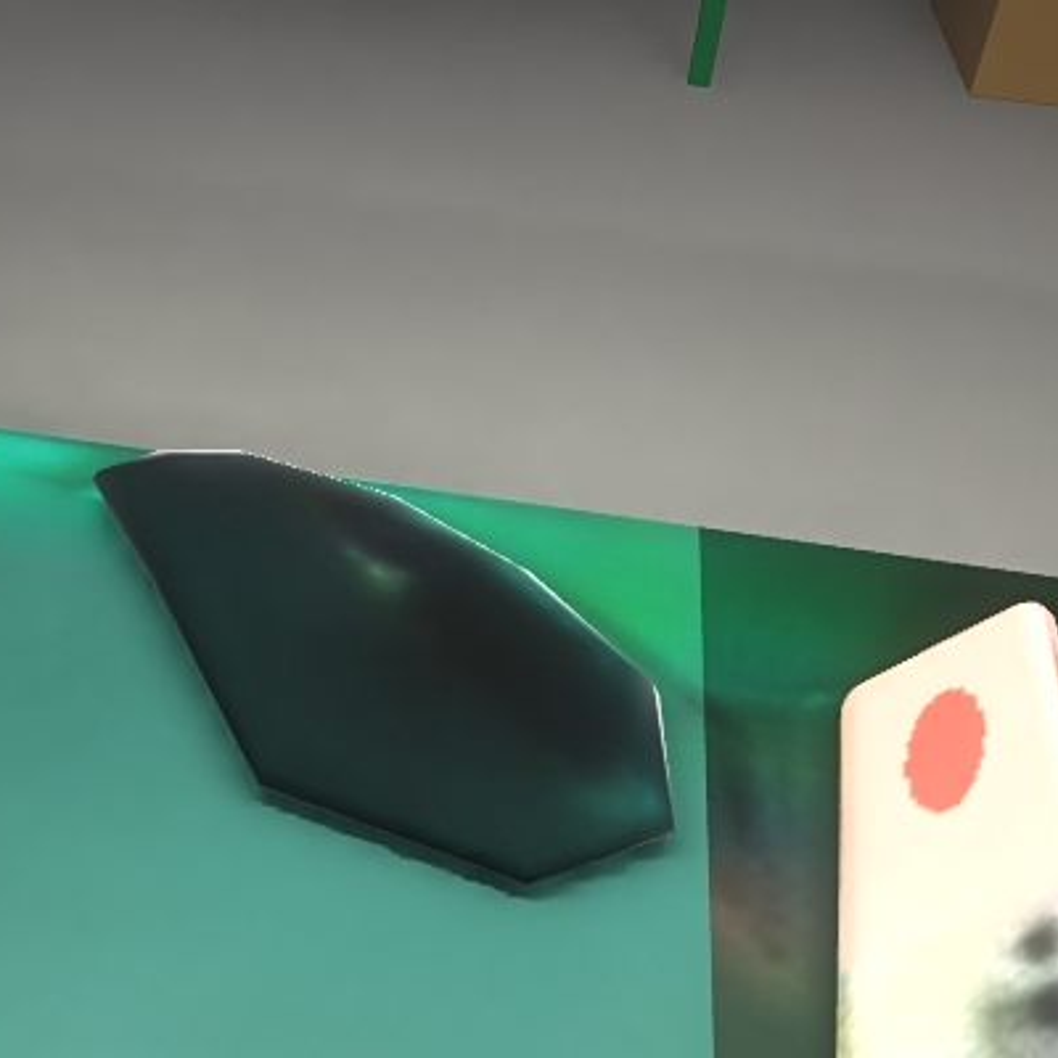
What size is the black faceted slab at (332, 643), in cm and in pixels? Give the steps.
True span ≈ 20.3 cm
Edges: (150, 577), (666, 766)
Span in the image = √((666 - 150)² + (766 - 577)²) = 550 px
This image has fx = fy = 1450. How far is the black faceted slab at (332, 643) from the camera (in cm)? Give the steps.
Depth = focal length × true span / span in the image = 1450 × 20.3 / 550 = 53.5 cm
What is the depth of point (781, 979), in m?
0.444
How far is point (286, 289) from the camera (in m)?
2.246
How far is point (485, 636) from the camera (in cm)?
52.0
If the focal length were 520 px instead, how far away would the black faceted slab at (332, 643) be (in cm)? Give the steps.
Depth = focal length × true span / span in the image = 520 × 20.3 / 550 = 19.2 cm
